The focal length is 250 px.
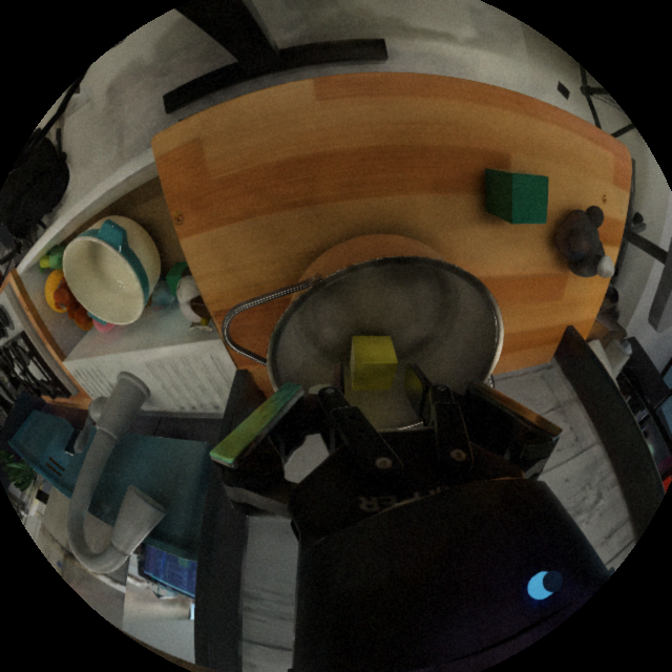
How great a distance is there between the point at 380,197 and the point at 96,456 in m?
0.331

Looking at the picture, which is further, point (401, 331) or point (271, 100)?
point (401, 331)

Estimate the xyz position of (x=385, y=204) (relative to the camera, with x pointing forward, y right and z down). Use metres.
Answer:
(0.130, 0.029, -0.076)

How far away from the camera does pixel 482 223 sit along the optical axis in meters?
0.134

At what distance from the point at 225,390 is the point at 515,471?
0.244 metres

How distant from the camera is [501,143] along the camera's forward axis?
3.87 inches

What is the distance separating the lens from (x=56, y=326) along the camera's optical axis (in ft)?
0.683

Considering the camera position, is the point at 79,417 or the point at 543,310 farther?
the point at 79,417

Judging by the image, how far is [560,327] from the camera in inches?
7.43

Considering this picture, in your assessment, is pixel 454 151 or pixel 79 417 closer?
pixel 454 151

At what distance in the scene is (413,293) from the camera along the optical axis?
166 mm

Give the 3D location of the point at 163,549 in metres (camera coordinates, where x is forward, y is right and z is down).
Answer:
(0.109, -0.132, 0.163)

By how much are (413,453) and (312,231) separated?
12.7 centimetres

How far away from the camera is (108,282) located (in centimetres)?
23.5

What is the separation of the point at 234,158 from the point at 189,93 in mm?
680

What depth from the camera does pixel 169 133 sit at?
3.62 inches

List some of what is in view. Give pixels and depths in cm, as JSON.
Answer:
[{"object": "green block", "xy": [518, 196], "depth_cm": 9.5}, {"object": "tap spout", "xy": [128, 527], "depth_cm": 10.0}, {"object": "grey plush toy", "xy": [581, 259], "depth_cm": 11.5}, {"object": "teal planter", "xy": [67, 431], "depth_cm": 23.4}, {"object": "yellow block", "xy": [374, 361], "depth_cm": 16.4}]

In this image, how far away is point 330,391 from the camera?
120 millimetres
